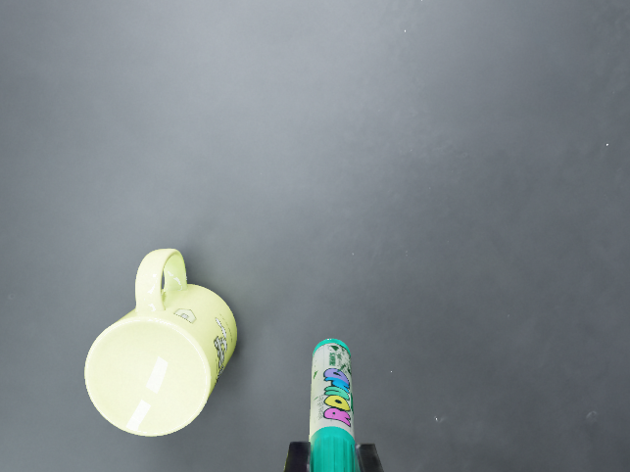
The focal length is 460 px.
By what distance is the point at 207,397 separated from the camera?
30.3 centimetres

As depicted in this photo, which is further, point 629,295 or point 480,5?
point 629,295

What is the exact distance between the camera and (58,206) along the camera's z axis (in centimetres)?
38.6

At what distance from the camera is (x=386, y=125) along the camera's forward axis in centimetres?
37.6

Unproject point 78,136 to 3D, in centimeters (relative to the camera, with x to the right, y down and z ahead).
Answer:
(-19.3, -8.1, 37.9)

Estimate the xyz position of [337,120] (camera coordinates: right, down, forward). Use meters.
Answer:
(0.018, -0.093, 0.376)

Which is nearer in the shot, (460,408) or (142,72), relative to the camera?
(142,72)

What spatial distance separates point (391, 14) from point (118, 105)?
231mm

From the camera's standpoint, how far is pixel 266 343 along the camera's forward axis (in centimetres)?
39.8

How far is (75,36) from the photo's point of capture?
371mm

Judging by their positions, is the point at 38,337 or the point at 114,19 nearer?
the point at 114,19

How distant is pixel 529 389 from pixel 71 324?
40.6 centimetres

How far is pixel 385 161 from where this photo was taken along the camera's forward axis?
0.379 meters

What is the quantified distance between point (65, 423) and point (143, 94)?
0.297 meters

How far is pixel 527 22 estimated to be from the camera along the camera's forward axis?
1.202ft

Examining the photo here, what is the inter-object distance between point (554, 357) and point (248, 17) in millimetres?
384

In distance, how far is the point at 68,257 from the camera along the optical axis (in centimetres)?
39.1
